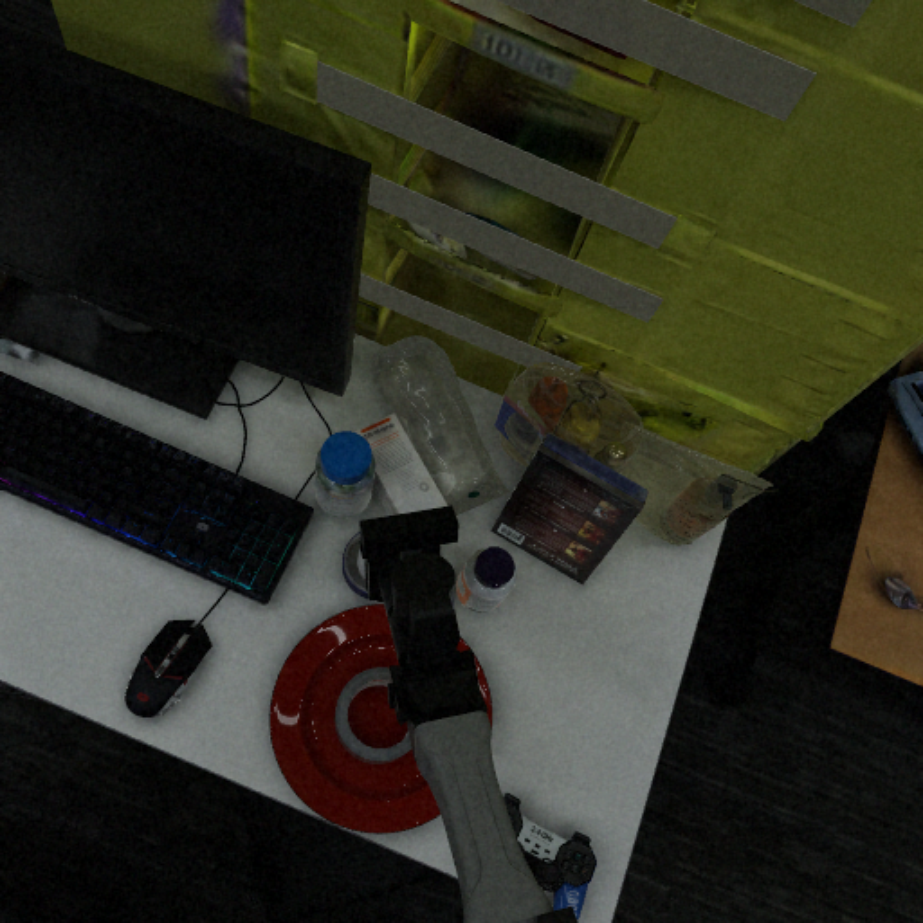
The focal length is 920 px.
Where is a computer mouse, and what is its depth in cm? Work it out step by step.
Position in the image: (146, 693)
Endpoints: (137, 715), (194, 620)
Size in pixels = √((194 - 137)² + (715 - 620)²) = 111 px
Actual size ≈ 12.2 cm
Distance from the camera = focal length · actual size / size in pixels = 920 · 12.2 / 111 = 101.1 cm
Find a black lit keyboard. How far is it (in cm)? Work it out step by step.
Position in the image: (78, 484)
Endpoints: (114, 540), (158, 440)
Size in pixels = √((158 - 114)² + (540 - 440)²) = 109 px
Actual size ≈ 13.3 cm
Distance from the camera = focal length · actual size / size in pixels = 920 · 13.3 / 109 = 112.3 cm
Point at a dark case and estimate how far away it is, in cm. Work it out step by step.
Position in the image: (588, 520)
Endpoints: (519, 481), (618, 539)
Size in pixels = √((618 - 519)² + (539 - 481)²) = 115 px
Actual size ≈ 13.7 cm
Distance from the camera = focal length · actual size / size in pixels = 920 · 13.7 / 115 = 109.6 cm
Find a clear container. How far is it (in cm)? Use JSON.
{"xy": [675, 511], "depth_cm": 114.9}
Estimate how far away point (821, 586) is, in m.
2.038
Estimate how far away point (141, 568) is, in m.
1.110
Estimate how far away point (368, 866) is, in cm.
168.8
